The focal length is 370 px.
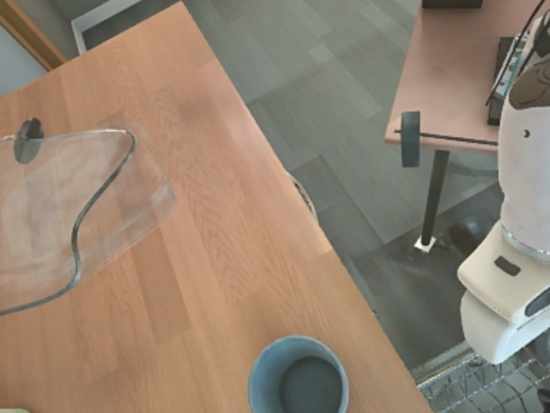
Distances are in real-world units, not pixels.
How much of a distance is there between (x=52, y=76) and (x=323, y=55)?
1454mm

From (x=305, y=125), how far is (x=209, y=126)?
47.27 inches

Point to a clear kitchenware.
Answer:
(32, 197)

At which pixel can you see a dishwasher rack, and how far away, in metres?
(473,357), 0.479 metres

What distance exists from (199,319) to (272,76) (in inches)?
68.49

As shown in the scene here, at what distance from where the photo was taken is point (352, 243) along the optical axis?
1.428 meters

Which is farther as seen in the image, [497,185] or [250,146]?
[497,185]

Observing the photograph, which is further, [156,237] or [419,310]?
[419,310]

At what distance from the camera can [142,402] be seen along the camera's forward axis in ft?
1.439

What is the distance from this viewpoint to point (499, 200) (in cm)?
135.6

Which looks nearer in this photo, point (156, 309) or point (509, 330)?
point (509, 330)

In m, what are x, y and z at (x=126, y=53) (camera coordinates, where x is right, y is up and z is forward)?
(-0.310, 0.319, 0.797)

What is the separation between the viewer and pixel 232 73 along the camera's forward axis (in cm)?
209.1

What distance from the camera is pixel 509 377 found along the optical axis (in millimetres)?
892

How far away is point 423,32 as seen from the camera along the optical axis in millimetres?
792

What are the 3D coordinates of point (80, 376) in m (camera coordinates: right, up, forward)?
(-0.246, -0.216, 0.475)

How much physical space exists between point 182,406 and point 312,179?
4.174 ft

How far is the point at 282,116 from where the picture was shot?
1.840 meters

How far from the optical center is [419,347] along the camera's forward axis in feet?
3.919
